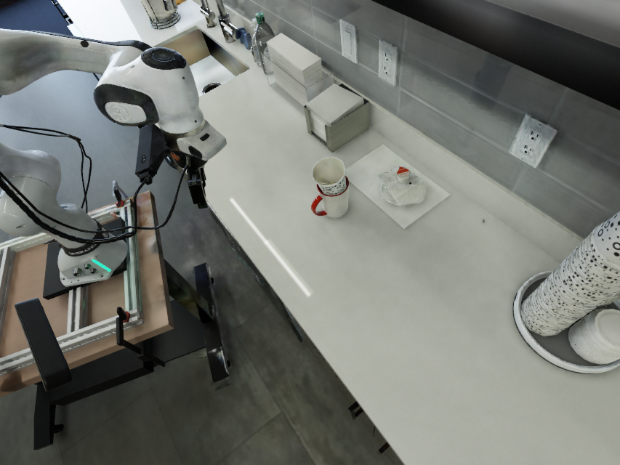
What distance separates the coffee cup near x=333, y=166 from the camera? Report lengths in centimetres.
around 95.9 cm
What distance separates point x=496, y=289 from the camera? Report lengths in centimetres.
around 87.0 cm
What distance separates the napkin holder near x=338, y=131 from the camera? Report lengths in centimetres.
around 114.0 cm
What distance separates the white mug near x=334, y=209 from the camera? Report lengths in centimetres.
around 100.6 cm
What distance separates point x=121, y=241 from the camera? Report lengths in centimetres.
around 118.7 cm
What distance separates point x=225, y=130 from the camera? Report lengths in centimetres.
around 133.1 cm
